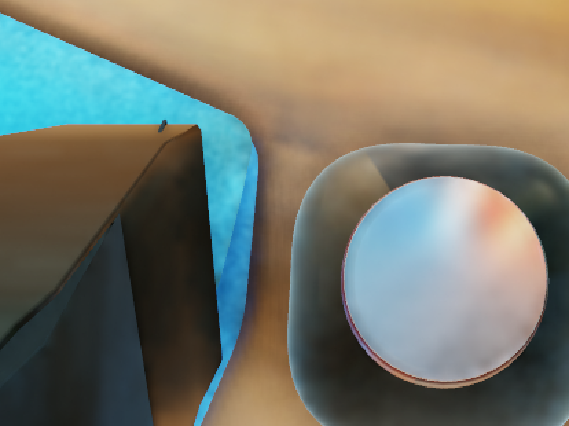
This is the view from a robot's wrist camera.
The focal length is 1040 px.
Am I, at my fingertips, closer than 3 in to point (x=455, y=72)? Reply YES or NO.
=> YES
